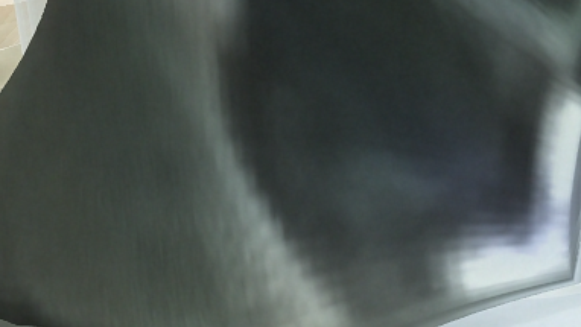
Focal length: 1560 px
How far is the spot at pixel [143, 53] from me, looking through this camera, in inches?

7.2 inches

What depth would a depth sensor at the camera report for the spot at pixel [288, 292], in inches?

7.5 inches

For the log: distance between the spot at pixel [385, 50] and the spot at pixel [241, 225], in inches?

1.1 inches

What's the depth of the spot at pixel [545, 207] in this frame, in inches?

7.4 inches

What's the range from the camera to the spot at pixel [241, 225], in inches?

7.4 inches

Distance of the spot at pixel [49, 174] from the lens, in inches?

7.8 inches

